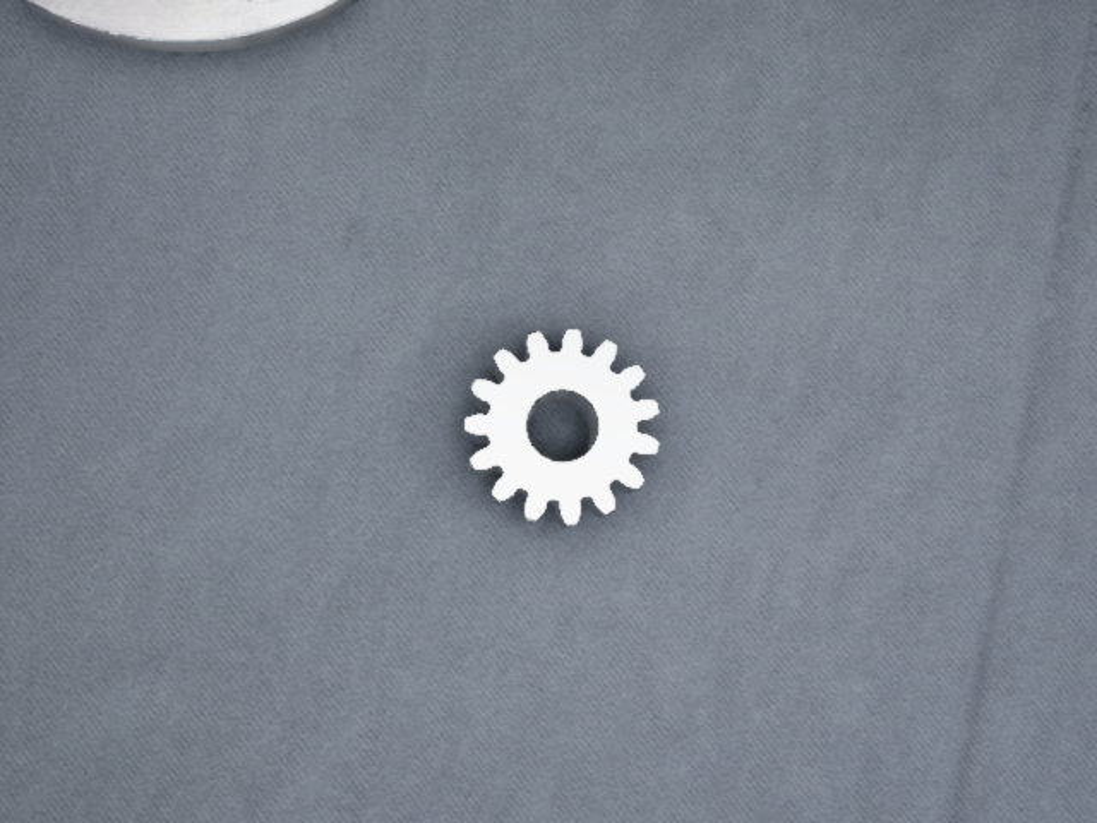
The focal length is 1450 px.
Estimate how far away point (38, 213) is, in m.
0.333
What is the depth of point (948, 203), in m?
0.341
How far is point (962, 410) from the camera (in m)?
0.337
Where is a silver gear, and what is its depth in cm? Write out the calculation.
Position in the image: (511, 396)
Endpoints: (561, 345), (561, 526)
Size in pixels = 526 - 345 = 181 px
Real size ≈ 4.0 cm
Depth = focal length · real size / size in pixels = 1450 · 4.0 / 181 = 32.0 cm
